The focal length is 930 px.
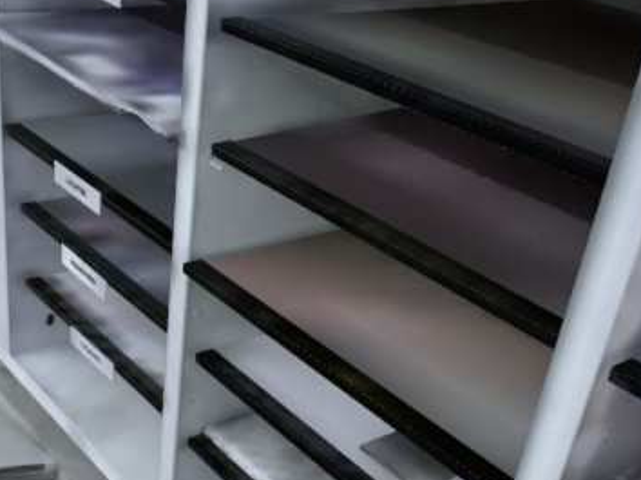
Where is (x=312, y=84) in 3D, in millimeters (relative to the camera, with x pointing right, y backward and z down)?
(-5, -524, -84)

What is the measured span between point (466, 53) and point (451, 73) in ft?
0.145

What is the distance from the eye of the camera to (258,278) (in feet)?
1.666

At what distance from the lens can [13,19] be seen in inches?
25.23

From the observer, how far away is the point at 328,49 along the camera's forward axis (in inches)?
17.23

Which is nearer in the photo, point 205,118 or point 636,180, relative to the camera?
point 636,180

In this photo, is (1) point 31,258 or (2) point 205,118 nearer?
(2) point 205,118

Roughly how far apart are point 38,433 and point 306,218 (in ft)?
2.016

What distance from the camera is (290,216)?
1.813 feet

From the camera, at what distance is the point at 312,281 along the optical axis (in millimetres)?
513

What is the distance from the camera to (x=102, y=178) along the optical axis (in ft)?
1.997

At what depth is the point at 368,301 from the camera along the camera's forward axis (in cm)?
50.0

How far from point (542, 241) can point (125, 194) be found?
27.9cm

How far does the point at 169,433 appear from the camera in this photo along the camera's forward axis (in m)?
0.570

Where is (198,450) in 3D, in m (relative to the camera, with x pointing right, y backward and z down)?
(-0.076, -0.561, 0.130)

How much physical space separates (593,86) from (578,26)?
139mm
